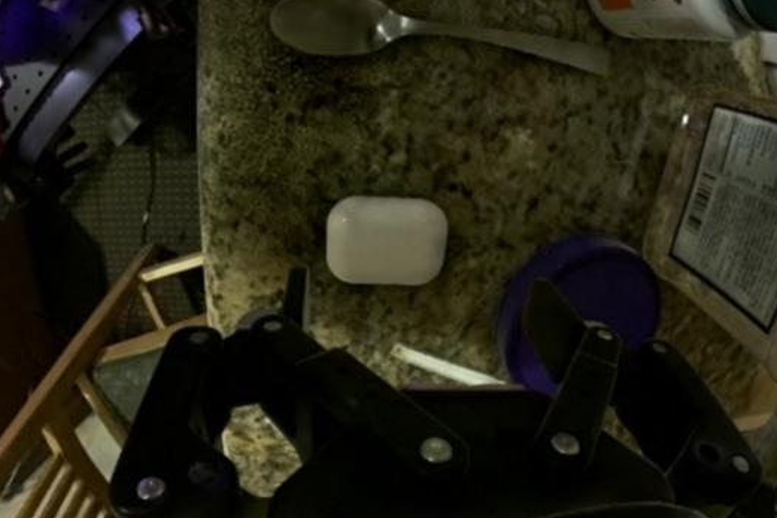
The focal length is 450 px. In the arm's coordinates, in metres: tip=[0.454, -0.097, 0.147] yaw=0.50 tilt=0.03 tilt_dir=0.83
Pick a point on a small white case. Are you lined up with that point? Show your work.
Small white case: pixel (409, 253)
Going straight down, the gripper lands at: (399, 236)
Error right in the picture ≈ 0.006 m
Error up in the picture ≈ -0.008 m
Picture right, in the arm's axes = (cos(yaw), sin(yaw)) = (cos(0.50), sin(0.50)) = (0.878, 0.479)
Picture up, in the arm's axes = (-sin(yaw), cos(yaw)) = (-0.479, 0.878)
Move = error right · picture right + error up · picture up = 0.006 · (0.878, 0.479) + (-0.008) · (-0.479, 0.878) = (0.009, -0.004) m
New position = tip + move = (0.454, -0.097) + (0.009, -0.004) = (0.463, -0.101) m
Distance to move = √(0.009² + (-0.004)²) = 0.010 m
Lined up (within 0.02 m)? 0.010 < 0.02, so yes
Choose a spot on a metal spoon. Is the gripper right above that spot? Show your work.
Metal spoon: pixel (302, 18)
Going straight down, the gripper lands at: (399, 236)
Error right in the picture ≈ -0.047 m
Error up in the picture ≈ 0.101 m
Picture right, in the arm's axes = (cos(yaw), sin(yaw)) = (cos(0.50), sin(0.50)) = (0.878, 0.479)
Picture up, in the arm's axes = (-sin(yaw), cos(yaw)) = (-0.479, 0.878)
Move = error right · picture right + error up · picture up = -0.047 · (0.878, 0.479) + 0.101 · (-0.479, 0.878) = (-0.090, 0.066) m
New position = tip + move = (0.454, -0.097) + (-0.090, 0.066) = (0.364, -0.031) m
Distance to move = √((-0.090)² + 0.066²) = 0.112 m
Lined up (within 0.02 m)? 0.112 ≥ 0.02, so no
